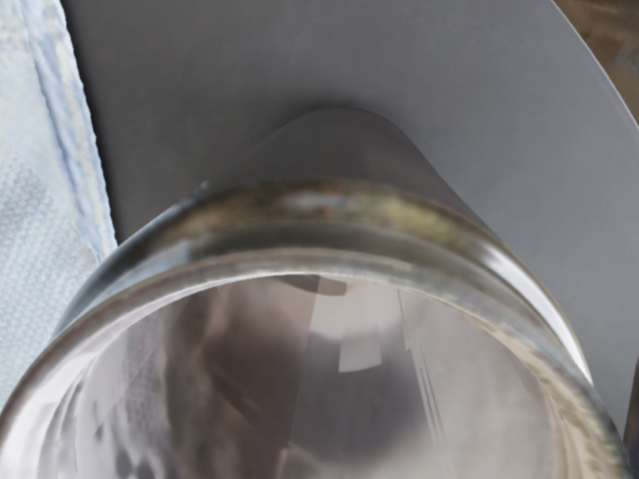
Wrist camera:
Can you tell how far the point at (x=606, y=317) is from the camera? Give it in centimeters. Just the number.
27.4

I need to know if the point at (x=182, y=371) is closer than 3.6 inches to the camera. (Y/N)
N

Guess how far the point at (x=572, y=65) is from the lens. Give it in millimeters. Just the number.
239

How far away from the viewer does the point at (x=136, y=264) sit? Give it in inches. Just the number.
2.5

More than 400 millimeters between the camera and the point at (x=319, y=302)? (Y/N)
N

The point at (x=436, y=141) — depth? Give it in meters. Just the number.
0.253

